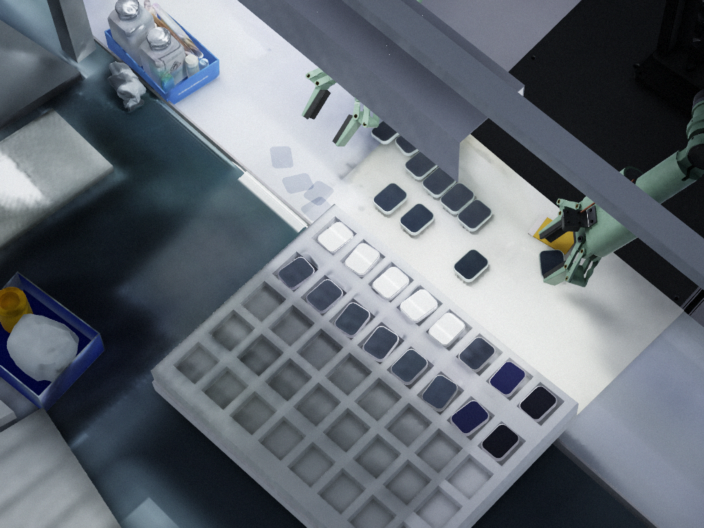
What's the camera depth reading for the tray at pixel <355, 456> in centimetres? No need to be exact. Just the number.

231

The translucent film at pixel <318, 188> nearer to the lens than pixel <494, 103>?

No.

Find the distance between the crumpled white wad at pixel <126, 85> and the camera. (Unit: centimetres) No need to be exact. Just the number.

265

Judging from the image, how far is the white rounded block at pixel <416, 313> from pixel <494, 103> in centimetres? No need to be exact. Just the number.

39

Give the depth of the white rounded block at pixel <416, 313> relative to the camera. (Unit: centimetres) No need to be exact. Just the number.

241

